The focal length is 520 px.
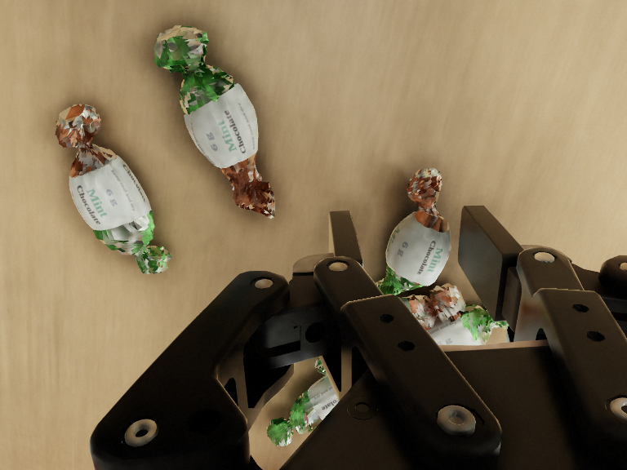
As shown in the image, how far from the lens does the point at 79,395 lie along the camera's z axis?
0.213m

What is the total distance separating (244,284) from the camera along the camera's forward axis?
4.73 inches

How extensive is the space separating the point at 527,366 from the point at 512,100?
0.337ft

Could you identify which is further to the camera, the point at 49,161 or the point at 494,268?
the point at 49,161

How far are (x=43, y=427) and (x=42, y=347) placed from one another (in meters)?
0.041

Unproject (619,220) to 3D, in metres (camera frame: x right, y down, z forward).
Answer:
(0.110, -0.005, 0.186)

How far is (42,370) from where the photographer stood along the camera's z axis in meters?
0.207

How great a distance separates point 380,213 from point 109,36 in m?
0.104

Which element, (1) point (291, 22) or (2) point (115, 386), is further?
(2) point (115, 386)

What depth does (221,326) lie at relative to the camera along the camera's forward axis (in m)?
0.104

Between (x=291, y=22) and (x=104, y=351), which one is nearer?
(x=291, y=22)

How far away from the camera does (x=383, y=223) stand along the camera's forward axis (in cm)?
18.5

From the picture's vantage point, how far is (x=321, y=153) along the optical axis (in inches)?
6.85

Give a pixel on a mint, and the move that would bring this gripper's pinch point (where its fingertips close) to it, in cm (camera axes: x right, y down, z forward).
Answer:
(414,250), offset (0.4, 0.6, 0.0)

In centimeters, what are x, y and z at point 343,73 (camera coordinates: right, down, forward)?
(0.9, -5.1, 16.4)

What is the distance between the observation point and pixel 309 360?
0.682 feet

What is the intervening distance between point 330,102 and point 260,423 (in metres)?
0.137

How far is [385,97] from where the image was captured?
0.167m
